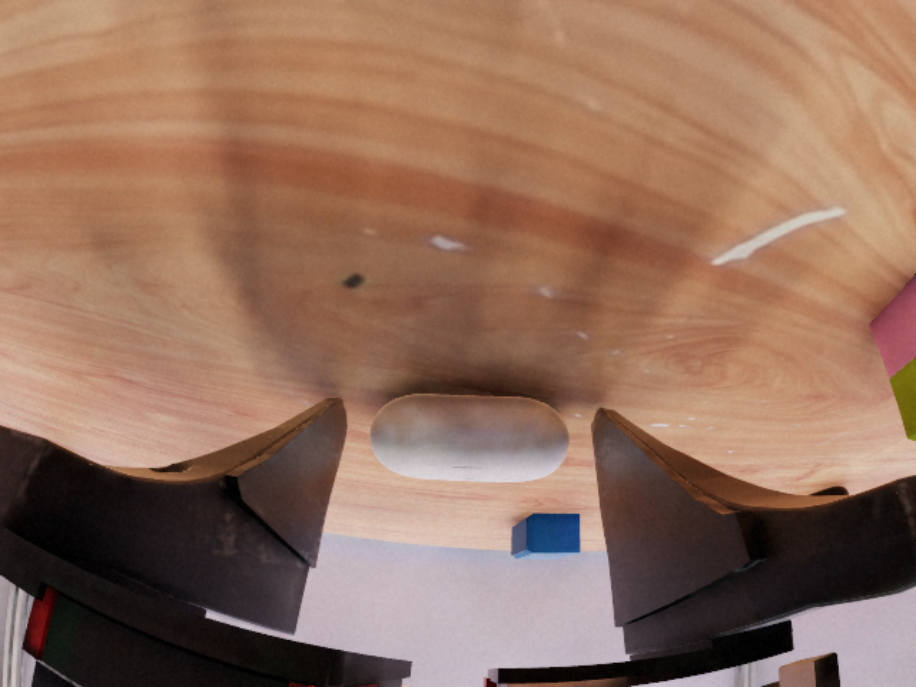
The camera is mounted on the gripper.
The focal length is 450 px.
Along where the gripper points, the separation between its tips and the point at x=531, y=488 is 2.8 centimeters.
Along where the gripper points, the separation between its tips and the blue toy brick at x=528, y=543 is 1.8 centimeters.
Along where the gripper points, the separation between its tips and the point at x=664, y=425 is 1.0 centimeters.
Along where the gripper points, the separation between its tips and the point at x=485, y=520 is 4.8 centimeters.
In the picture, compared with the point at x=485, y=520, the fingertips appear higher.
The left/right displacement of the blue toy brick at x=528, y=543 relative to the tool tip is 4.9 centimeters right.
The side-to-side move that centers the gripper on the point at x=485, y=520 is 1.7 centimeters right.
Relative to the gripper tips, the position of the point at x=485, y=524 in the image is lower.
